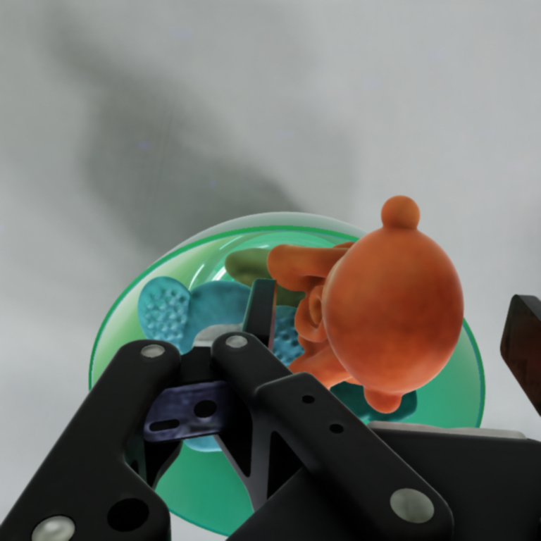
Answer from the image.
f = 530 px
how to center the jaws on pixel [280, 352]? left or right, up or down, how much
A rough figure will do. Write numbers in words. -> left: four centimetres, then down: four centimetres
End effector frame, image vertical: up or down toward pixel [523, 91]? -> up
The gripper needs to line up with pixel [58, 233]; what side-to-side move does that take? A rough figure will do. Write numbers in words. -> left: fifteen centimetres
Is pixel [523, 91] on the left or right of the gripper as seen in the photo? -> right
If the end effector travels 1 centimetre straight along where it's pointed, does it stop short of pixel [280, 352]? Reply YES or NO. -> YES
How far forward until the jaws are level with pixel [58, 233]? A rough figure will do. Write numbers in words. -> nine centimetres
